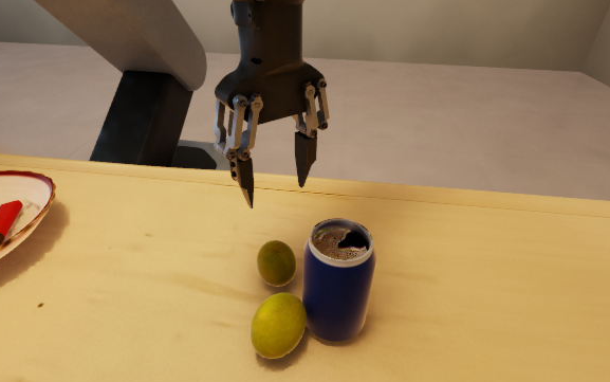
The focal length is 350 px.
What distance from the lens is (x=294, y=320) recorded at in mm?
323

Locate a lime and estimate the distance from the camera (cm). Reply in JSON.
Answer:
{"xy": [278, 311], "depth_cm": 32.2}

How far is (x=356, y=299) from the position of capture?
0.317 meters

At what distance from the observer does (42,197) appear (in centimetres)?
49.0

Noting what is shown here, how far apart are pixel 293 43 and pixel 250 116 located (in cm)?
6.4

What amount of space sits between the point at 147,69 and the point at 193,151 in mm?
255

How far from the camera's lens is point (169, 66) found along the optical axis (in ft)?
2.580

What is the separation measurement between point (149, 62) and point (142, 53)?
40mm

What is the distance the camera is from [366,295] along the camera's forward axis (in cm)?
32.5

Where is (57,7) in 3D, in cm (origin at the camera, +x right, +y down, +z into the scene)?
(-45.0, -33.2, 61.6)

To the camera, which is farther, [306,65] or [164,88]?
[164,88]

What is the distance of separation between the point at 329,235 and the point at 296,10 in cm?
19.2

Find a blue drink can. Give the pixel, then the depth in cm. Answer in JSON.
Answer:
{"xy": [333, 316], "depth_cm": 32.6}

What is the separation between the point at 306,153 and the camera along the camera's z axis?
335mm

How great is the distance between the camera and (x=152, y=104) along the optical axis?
79.2 cm

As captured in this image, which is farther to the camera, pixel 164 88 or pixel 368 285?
pixel 164 88

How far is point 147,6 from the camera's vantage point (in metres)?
0.668

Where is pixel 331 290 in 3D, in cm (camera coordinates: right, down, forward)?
(2.3, 8.7, 30.6)

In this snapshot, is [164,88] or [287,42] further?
[164,88]
